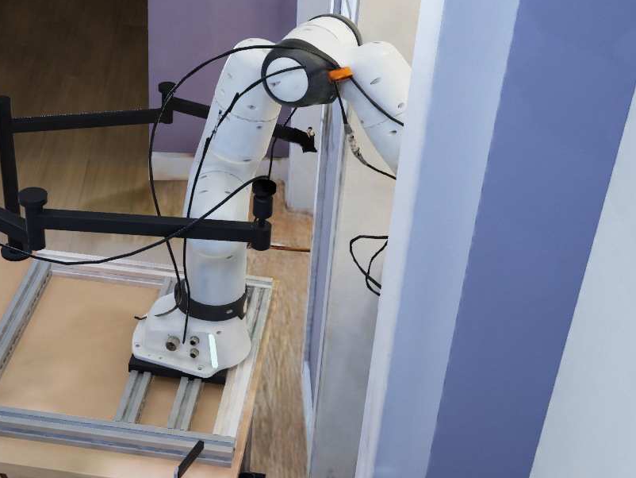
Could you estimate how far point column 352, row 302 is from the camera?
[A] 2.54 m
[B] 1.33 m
A
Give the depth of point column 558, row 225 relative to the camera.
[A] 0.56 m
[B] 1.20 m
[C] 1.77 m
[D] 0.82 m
B
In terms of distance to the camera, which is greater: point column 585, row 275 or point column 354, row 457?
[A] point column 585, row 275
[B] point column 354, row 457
B
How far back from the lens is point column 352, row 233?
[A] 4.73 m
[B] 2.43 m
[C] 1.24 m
B
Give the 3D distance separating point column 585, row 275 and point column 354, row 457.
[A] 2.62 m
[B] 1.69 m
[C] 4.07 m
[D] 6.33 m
B
